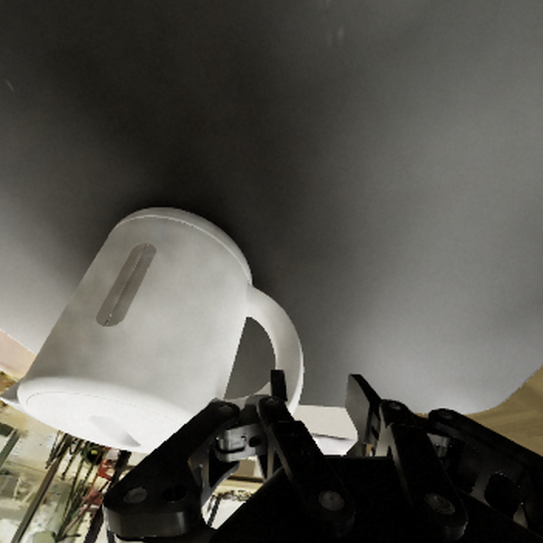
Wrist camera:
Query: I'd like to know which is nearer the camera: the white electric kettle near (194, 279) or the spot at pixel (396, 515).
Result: the spot at pixel (396, 515)
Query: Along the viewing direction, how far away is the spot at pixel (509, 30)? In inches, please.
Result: approx. 7.0 inches
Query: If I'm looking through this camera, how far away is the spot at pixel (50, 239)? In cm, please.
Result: approx. 30.1 centimeters
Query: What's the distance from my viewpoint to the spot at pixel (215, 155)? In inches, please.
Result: approx. 9.1 inches
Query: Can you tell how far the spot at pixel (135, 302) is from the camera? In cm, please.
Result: approx. 18.1 centimeters
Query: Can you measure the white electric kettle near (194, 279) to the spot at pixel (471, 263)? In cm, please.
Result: approx. 21.5 centimeters
